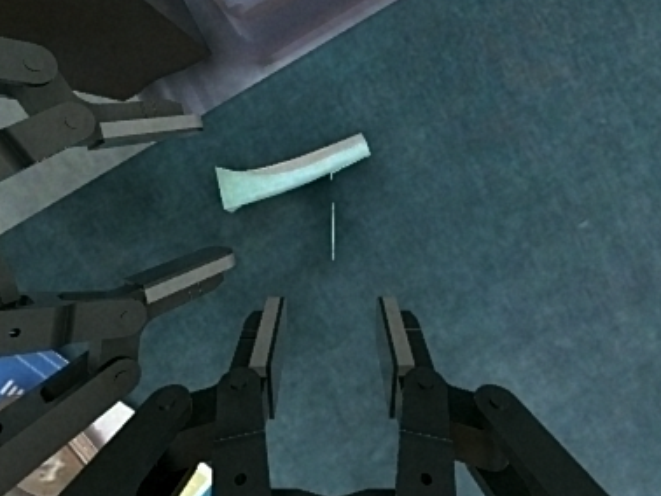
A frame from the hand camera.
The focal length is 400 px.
viewer distance to the point at (352,205) - 207 mm
range to the point at (118,392) - 137 mm
viewer distance to the point at (385,486) - 251 mm
the point at (231,282) distance from viewpoint - 218 mm
the point at (357,103) range from camera - 193 mm
lens-to-point at (406,304) distance - 223 mm
depth reading for the point at (16,240) - 211 mm
